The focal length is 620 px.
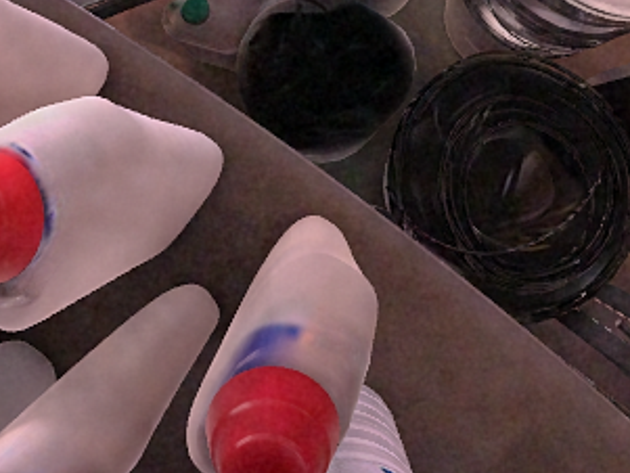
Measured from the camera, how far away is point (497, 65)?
96.4 cm

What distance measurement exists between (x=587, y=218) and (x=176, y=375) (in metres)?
0.90

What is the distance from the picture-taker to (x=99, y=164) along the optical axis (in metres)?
0.17

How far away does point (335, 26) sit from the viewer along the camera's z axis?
911 millimetres

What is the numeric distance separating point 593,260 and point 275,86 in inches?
22.56

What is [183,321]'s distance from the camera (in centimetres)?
31.0

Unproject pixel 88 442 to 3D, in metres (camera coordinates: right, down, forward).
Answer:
(-0.071, 0.062, 0.178)

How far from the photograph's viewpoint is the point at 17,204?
138 millimetres

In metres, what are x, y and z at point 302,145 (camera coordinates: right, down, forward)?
(-0.020, -0.141, 0.961)

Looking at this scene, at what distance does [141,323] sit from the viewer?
28.7 cm

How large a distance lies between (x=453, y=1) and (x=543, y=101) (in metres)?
0.32

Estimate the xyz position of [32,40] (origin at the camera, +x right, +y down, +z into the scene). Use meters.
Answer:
(-0.130, -0.095, 0.262)

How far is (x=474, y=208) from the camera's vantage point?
3.527 feet

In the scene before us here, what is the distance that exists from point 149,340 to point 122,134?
0.11m

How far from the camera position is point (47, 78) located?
0.974ft

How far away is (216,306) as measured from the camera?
385mm
